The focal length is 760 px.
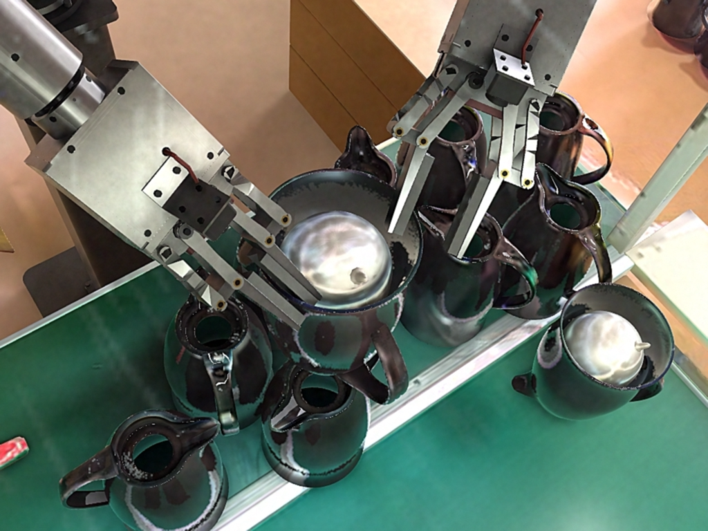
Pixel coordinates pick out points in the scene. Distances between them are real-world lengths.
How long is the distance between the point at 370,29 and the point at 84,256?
766mm

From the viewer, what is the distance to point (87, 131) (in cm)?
41.8

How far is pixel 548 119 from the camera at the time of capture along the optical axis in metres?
1.084

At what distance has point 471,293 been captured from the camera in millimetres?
901

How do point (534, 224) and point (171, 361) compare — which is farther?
point (534, 224)

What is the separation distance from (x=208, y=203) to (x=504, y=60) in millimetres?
216

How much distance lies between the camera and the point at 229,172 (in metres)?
0.484

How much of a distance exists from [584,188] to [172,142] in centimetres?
62.2

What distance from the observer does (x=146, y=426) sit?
76.2 cm

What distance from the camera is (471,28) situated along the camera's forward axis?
0.505 meters

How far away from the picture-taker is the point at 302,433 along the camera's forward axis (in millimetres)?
781

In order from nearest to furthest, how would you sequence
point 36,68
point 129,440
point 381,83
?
point 36,68 → point 129,440 → point 381,83

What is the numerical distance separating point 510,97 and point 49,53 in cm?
27.9

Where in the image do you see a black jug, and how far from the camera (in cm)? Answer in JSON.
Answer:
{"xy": [132, 497], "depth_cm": 73.0}

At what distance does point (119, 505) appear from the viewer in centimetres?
75.1

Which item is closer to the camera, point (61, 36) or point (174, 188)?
point (61, 36)

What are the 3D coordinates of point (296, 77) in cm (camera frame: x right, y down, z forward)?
(-15.8, -52.0, 209.6)

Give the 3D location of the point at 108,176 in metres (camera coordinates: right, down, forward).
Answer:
(-0.140, -0.051, 0.431)
